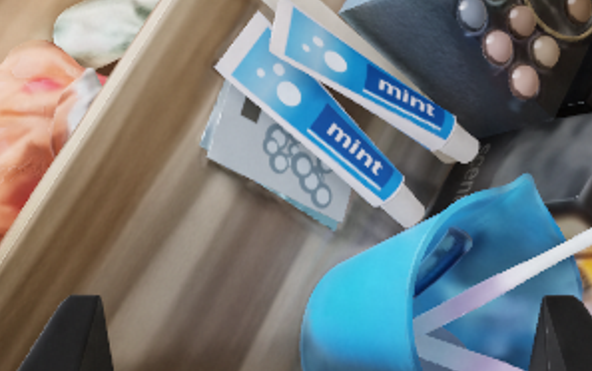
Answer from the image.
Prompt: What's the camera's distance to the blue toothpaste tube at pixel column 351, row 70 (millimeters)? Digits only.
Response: 674

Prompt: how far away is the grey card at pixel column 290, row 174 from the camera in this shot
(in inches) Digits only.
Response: 26.3

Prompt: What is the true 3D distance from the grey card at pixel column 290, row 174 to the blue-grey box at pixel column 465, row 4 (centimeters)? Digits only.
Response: 11.6

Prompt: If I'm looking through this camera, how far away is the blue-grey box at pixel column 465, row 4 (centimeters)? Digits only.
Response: 65.5

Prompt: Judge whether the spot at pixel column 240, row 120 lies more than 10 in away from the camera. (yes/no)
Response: yes

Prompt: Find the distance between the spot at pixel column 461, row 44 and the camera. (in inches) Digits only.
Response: 26.5

